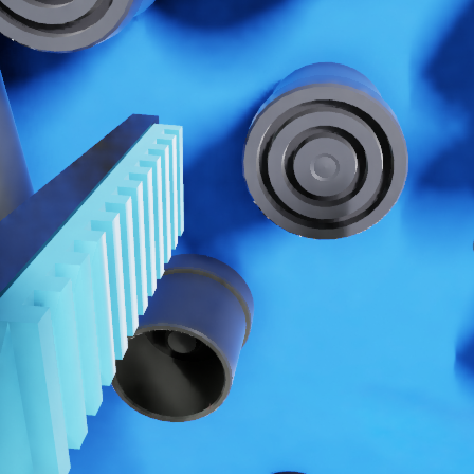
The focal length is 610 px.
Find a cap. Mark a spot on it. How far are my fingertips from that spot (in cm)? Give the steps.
Where the fingertips would meet: pixel (331, 188), depth ~ 8.8 cm
Cap: pixel (307, 130), depth ~ 11.8 cm
Forward = object depth - fingertip depth = 11.8 - 8.8 = 3.0 cm
Right of the fingertips ~ -0.4 cm
Down from the fingertips ~ -1.3 cm
Total distance = sqrt(forward**2 + right**2 + down**2) = sqrt(3.0**2 + (-0.4)**2 + (-1.3)**2) = 3.3 cm
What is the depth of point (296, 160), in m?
0.118
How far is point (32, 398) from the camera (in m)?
0.045
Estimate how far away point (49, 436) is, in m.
0.046
